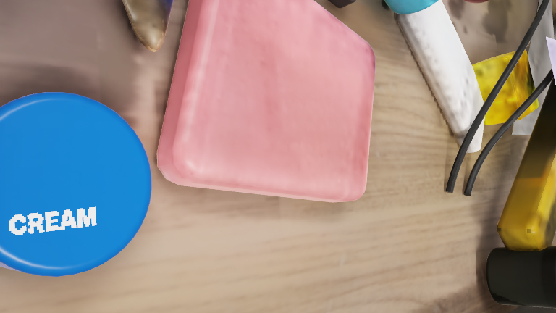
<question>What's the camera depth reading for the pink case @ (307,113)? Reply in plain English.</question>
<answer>From the viewpoint of this photo, the pink case @ (307,113) is 24.2 cm away.</answer>
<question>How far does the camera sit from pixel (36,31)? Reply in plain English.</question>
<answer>The distance from the camera to pixel (36,31) is 18.0 cm.</answer>
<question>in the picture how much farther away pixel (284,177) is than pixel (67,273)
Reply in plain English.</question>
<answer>How much farther pixel (284,177) is than pixel (67,273) from the camera: 7.9 cm.</answer>
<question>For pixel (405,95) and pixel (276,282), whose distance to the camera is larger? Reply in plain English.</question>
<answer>When pixel (405,95) and pixel (276,282) are compared by camera distance, the farther is pixel (405,95).</answer>
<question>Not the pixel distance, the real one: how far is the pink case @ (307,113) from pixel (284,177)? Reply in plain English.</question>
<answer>Straight-line distance, the pink case @ (307,113) to pixel (284,177): 3.9 cm.</answer>
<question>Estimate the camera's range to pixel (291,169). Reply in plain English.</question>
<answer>In camera coordinates, pixel (291,169) has a depth of 22.9 cm.</answer>
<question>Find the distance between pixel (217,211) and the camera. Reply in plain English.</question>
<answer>Relative to the camera, pixel (217,211) sits at a depth of 22.7 cm.</answer>
